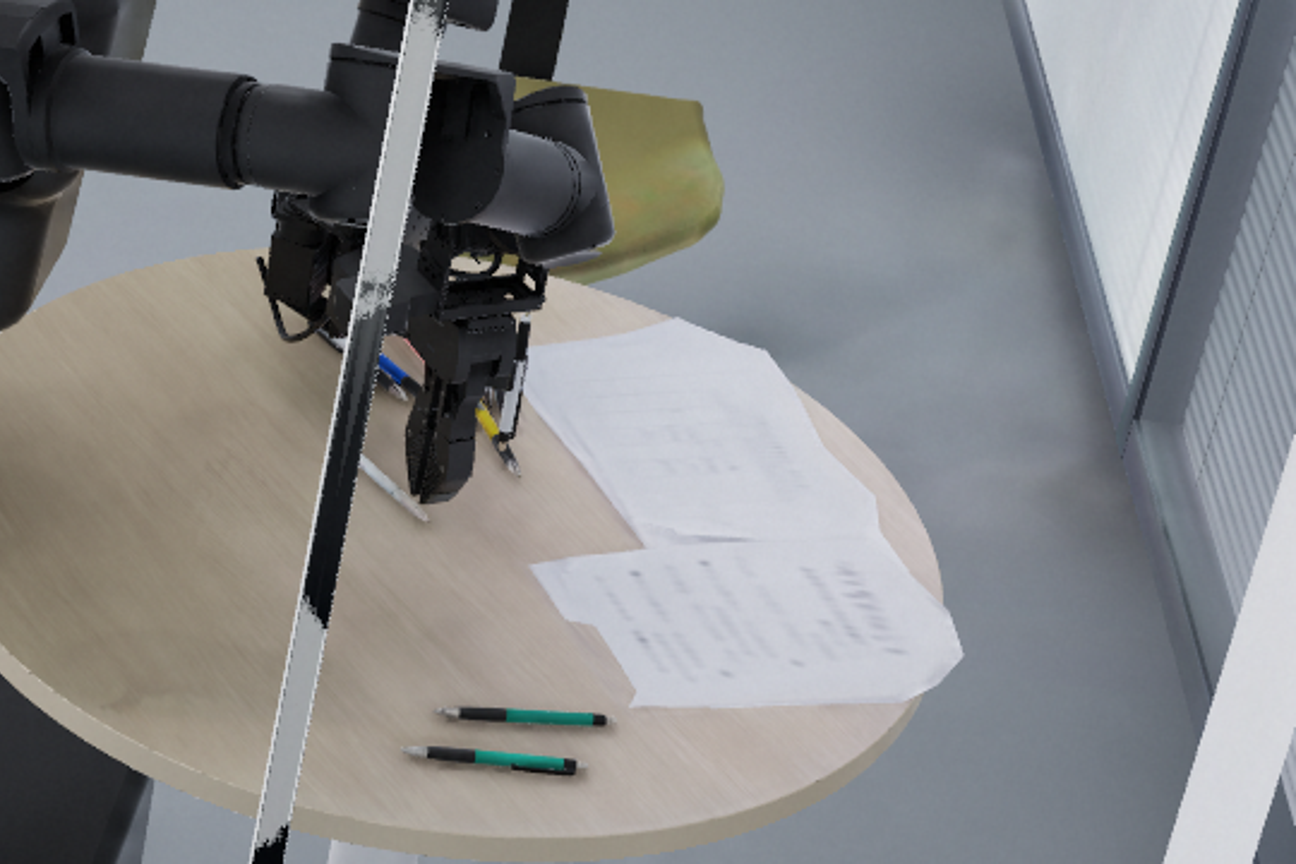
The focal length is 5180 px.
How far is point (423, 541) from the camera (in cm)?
427.9
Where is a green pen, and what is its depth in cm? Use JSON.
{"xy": [558, 766], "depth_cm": 403.4}
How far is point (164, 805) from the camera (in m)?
5.16
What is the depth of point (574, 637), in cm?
419.9
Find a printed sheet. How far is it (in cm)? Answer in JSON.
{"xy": [778, 594], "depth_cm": 429.1}
